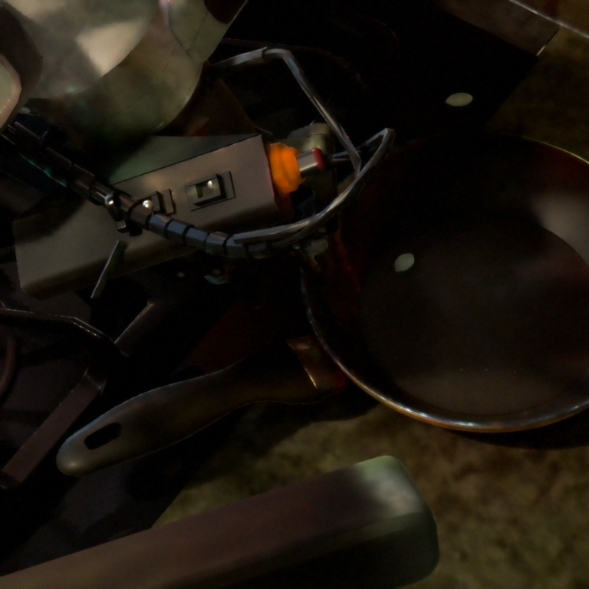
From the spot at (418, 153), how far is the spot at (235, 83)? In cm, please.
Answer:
Roughly 13.8 cm in a straight line.
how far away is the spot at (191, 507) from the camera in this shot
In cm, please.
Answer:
The spot at (191, 507) sits about 112.1 cm away.
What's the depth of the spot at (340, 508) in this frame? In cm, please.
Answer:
Somewhere near 65.9 cm.
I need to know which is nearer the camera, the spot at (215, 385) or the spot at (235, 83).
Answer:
The spot at (215, 385) is nearer.
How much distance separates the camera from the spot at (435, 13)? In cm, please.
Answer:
131.7 cm from the camera.
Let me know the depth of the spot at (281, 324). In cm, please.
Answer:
118.5 cm, roughly.
